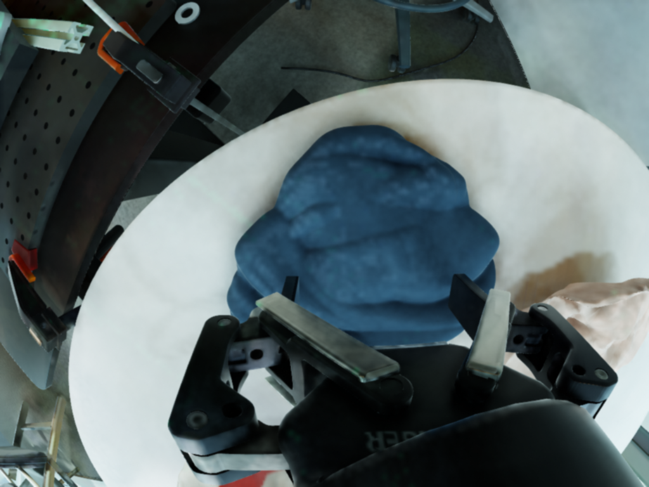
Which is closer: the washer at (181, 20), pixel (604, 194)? washer at (181, 20)
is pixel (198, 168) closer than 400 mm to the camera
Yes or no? Yes.
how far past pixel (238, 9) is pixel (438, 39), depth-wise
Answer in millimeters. 648
